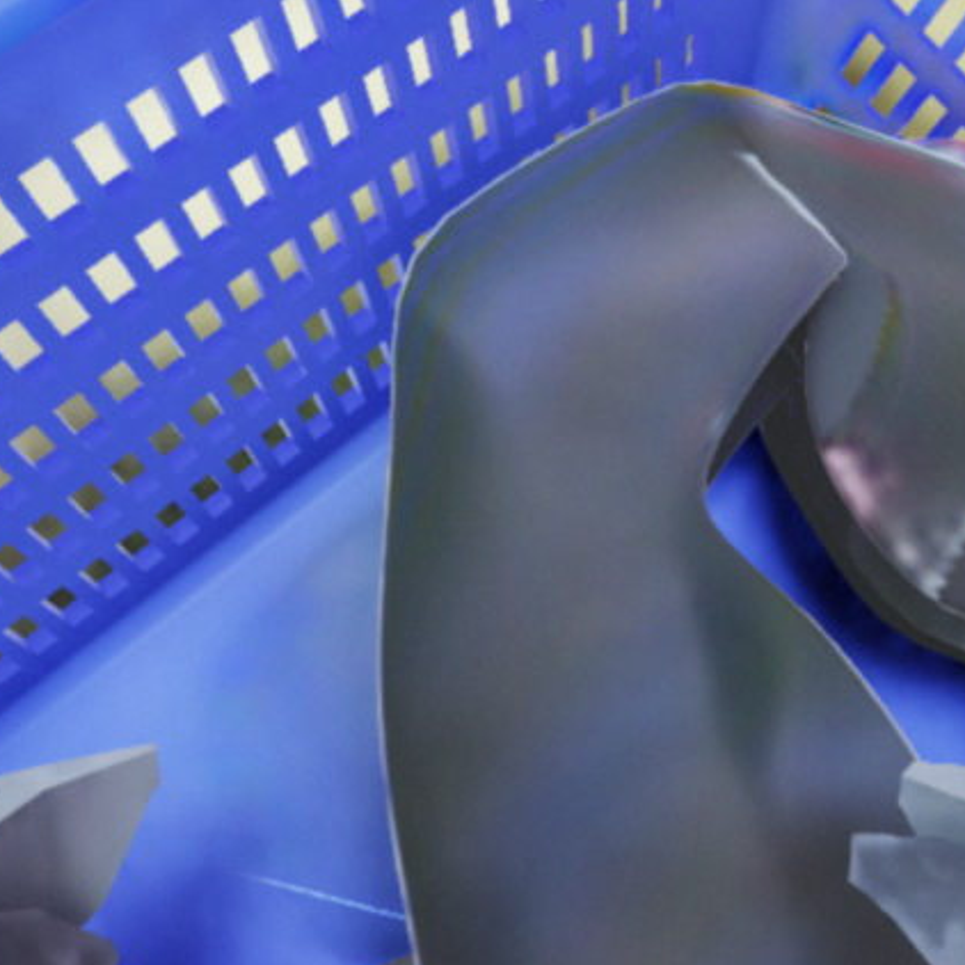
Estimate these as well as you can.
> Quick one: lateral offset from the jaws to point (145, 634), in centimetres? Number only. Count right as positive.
-6.6
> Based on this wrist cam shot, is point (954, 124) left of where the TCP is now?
No.
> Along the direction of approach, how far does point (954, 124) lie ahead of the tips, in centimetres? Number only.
9.6
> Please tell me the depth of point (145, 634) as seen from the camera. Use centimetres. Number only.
20.7
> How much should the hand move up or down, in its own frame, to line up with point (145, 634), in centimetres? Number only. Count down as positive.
1.1
